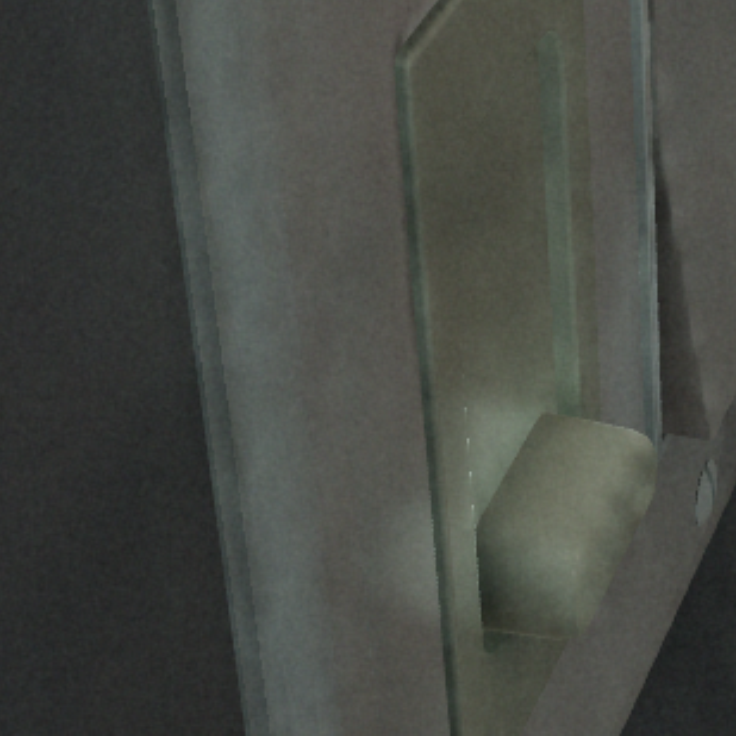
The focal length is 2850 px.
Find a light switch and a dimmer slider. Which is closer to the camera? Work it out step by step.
Light switch: pixel (713, 239), depth ≈ 24.9 cm
Dimmer slider: pixel (563, 529), depth ≈ 20.9 cm
Comparison: 20.9 < 24.9
Closer to the camera: dimmer slider
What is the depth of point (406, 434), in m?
0.189
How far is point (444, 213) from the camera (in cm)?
18.8
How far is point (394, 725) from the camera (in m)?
0.195
